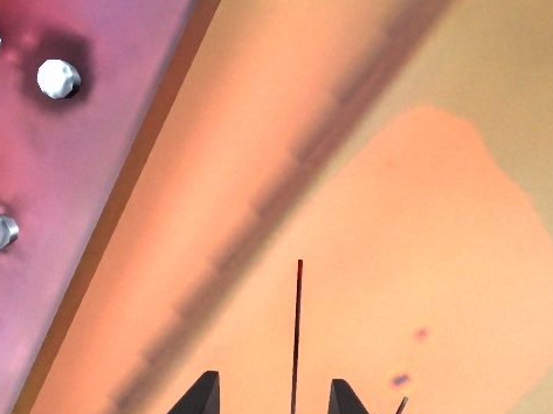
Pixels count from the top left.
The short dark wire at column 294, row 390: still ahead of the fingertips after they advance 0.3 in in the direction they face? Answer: Yes
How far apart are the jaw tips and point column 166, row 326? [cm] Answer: ~4.1 cm
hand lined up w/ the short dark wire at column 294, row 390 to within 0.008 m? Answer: No
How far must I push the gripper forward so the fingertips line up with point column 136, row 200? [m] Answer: ~0.035 m
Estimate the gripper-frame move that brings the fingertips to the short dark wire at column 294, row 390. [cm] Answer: Right by 0.5 cm, down by 1.8 cm, forward by 2.0 cm
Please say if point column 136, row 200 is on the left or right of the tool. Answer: Left
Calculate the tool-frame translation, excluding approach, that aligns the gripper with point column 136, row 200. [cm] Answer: Left by 3.9 cm, up by 3.3 cm
